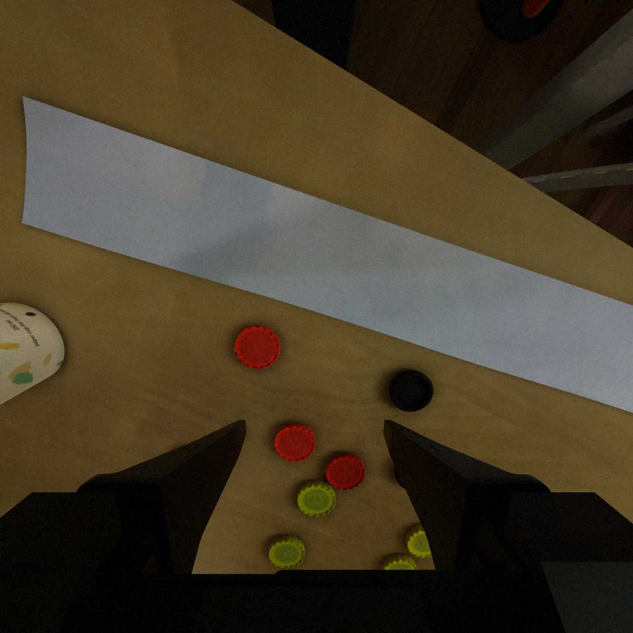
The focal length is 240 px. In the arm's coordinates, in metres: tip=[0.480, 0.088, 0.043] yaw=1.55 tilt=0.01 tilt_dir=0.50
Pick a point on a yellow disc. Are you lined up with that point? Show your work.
Yellow disc: pixel (311, 501)
Going straight down, the gripper lands at: (314, 395)
Offset right in the image ≈ -0.003 m
Offset up in the image ≈ -0.095 m
Image right, in the arm's axes = (cos(yaw), sin(yaw)) = (cos(1.55), sin(1.55)) = (0.021, 1.000)
Image up, in the arm's axes = (-sin(yaw), cos(yaw)) = (-1.000, 0.021)
Move = offset right × image right + offset up × image up = -0.003 × (0.021, 1.000) + (-0.095) × (-1.000, 0.021) = (0.095, -0.005) m
New position = tip + move = (0.480, 0.088) + (0.095, -0.005) = (0.575, 0.083) m
Distance to move = √(0.095² + (-0.005)²) = 0.095 m
Lined up (within 0.02 m)? 0.095 ≥ 0.02, so no
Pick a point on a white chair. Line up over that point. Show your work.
White chair: pixel (569, 88)
Going straight down, the gripper lands at: (314, 395)
Offset right in the image ≈ 0.192 m
Offset up in the image ≈ 0.228 m
Image right, in the arm's axes = (cos(yaw), sin(yaw)) = (cos(1.55), sin(1.55)) = (0.021, 1.000)
Image up, in the arm's axes = (-sin(yaw), cos(yaw)) = (-1.000, 0.021)
Move = offset right × image right + offset up × image up = 0.192 × (0.021, 1.000) + 0.228 × (-1.000, 0.021) = (-0.224, 0.197) m
New position = tip + move = (0.480, 0.088) + (-0.224, 0.197) = (0.256, 0.285) m
Distance to move = √((-0.224)² + 0.197²) = 0.298 m
Lined up before moving (within 0.02 m)? 0.298 ≥ 0.02, so no
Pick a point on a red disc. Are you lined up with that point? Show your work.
Red disc: pixel (252, 350)
Going straight down, the gripper lands at: (314, 395)
Offset right in the image ≈ -0.045 m
Offset up in the image ≈ 0.038 m
Image right, in the arm's axes = (cos(yaw), sin(yaw)) = (cos(1.55), sin(1.55)) = (0.021, 1.000)
Image up, in the arm's axes = (-sin(yaw), cos(yaw)) = (-1.000, 0.021)
Move = offset right × image right + offset up × image up = -0.045 × (0.021, 1.000) + 0.038 × (-1.000, 0.021) = (-0.039, -0.044) m
New position = tip + move = (0.480, 0.088) + (-0.039, -0.044) = (0.441, 0.044) m
Distance to move = √((-0.039)² + (-0.044)²) = 0.059 m
Lined up (within 0.02 m)? 0.059 ≥ 0.02, so no
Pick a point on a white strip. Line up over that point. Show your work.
White strip: pixel (85, 188)
Going straight down, the gripper lands at: (314, 395)
Offset right in the image ≈ -0.144 m
Offset up in the image ≈ 0.145 m
Image right, in the arm's axes = (cos(yaw), sin(yaw)) = (cos(1.55), sin(1.55)) = (0.021, 1.000)
Image up, in the arm's axes = (-sin(yaw), cos(yaw)) = (-1.000, 0.021)
Move = offset right × image right + offset up × image up = -0.144 × (0.021, 1.000) + 0.145 × (-1.000, 0.021) = (-0.148, -0.141) m
New position = tip + move = (0.480, 0.088) + (-0.148, -0.141) = (0.332, -0.053) m
Distance to move = √((-0.148)² + (-0.141)²) = 0.204 m
Lined up before moving (within 0.02 m)? 0.204 ≥ 0.02, so no
